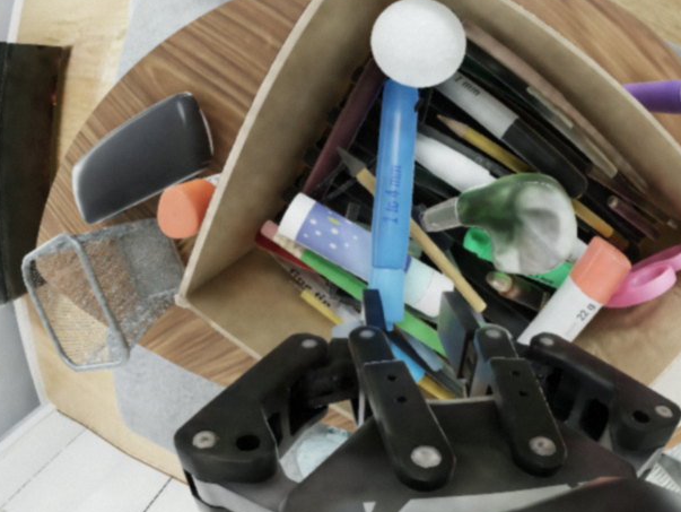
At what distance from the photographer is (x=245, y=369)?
0.347 m

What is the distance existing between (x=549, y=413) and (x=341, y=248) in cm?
13.0

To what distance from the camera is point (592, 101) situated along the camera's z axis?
0.472 feet

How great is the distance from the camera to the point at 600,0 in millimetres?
175

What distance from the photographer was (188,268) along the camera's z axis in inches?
7.62

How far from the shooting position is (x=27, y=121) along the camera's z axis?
1267mm

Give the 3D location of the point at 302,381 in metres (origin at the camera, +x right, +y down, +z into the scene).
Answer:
(-0.012, 0.039, 0.118)

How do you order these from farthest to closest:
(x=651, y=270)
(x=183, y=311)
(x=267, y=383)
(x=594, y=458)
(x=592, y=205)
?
1. (x=183, y=311)
2. (x=592, y=205)
3. (x=651, y=270)
4. (x=267, y=383)
5. (x=594, y=458)

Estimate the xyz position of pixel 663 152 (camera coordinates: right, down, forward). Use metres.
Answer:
(0.136, -0.047, 0.124)

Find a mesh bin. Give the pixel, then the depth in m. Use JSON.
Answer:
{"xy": [162, 269], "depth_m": 0.331}

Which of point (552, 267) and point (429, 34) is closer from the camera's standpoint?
point (429, 34)

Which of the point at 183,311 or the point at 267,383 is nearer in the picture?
the point at 267,383

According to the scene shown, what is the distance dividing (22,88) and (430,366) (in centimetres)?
186.3

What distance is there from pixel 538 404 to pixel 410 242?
0.499 ft

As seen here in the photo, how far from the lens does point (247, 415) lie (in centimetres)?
8.5

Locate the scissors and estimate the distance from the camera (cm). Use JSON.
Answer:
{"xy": [648, 287], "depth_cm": 14.8}

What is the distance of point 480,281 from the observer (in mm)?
230

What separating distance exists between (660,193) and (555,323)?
102mm

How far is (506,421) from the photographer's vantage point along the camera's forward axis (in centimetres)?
7.9

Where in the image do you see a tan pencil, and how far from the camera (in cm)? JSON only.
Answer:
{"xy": [425, 241], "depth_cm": 19.7}
